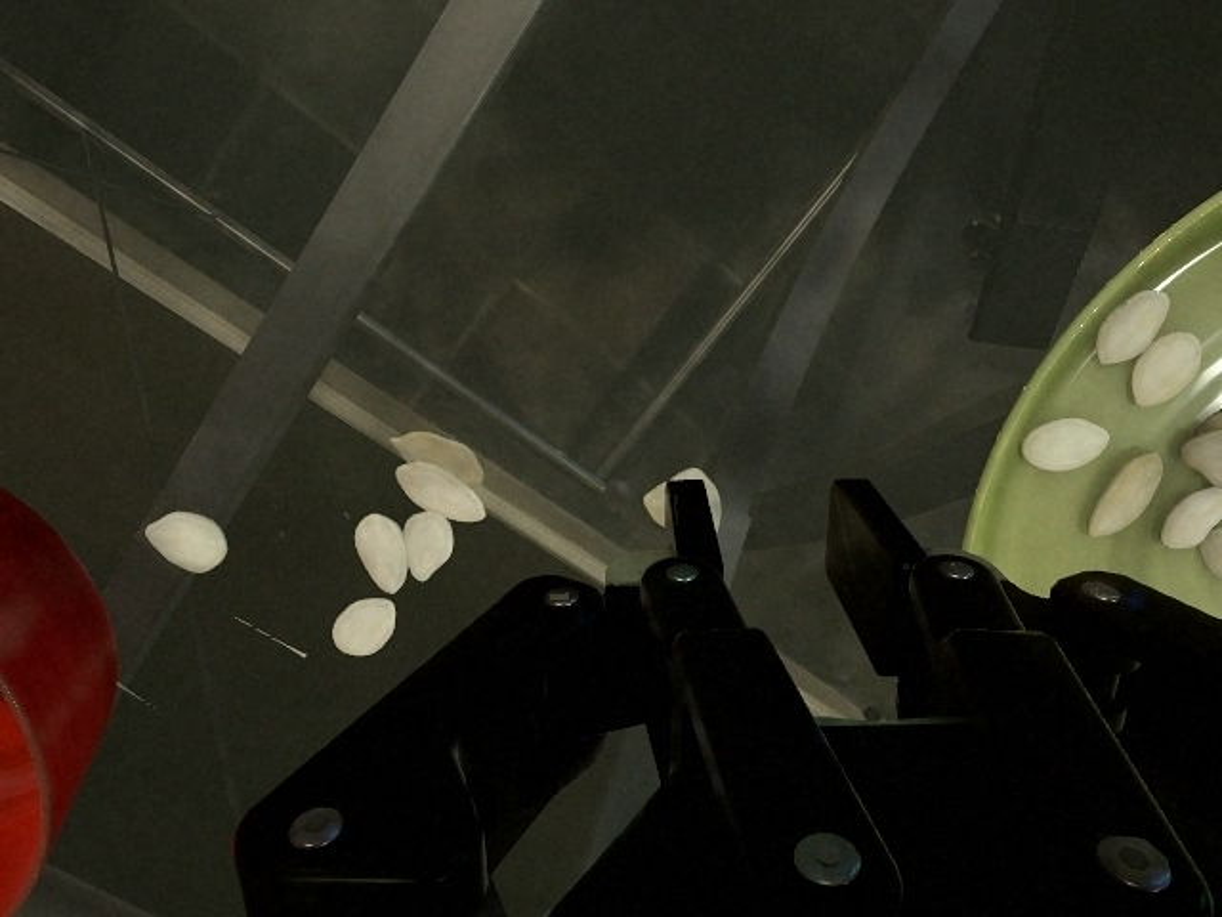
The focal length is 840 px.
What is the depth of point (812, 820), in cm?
7.3
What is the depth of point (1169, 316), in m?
0.175
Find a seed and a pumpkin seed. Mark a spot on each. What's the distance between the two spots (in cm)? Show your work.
Seed: pixel (384, 566), depth ≈ 19.3 cm
Pumpkin seed: pixel (1056, 453), depth ≈ 18.1 cm
Gap across the image ≈ 15.1 cm
Depth gap = 19.3 - 18.1 = 1.2 cm
Straight-line distance = √(gap across the image² + depth gap²) = √(15.1² + 1.2²) = 15.1 cm
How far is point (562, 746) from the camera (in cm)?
12.4
